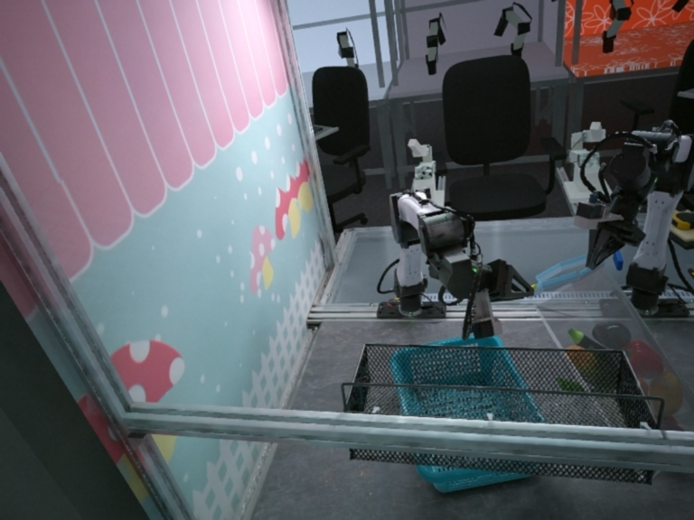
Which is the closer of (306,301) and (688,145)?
(688,145)

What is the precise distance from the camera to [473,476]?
88.4cm

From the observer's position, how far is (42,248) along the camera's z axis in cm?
55.7

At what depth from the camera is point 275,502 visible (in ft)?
3.32

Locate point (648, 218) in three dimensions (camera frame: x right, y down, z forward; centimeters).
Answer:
(71.3, -9.7, 118.2)

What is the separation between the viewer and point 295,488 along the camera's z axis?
1031mm

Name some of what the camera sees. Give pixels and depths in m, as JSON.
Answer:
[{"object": "black wire mesh basket", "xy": [362, 385], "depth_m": 0.602}]

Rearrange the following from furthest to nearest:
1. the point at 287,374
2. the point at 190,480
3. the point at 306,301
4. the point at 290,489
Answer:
the point at 306,301
the point at 287,374
the point at 290,489
the point at 190,480

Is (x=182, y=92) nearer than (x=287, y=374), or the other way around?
(x=182, y=92)

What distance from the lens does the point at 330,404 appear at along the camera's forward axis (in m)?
1.21

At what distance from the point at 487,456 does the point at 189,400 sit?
1.763 feet

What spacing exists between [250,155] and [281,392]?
0.61 meters

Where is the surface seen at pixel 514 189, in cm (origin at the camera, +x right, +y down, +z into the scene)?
(89.8, -38.0, 267.6)

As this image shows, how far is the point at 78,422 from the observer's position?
81.9 cm

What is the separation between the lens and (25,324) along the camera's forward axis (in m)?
0.73

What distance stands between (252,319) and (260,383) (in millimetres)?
160

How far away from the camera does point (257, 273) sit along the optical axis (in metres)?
1.17

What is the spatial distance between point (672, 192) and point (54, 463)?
1.32m
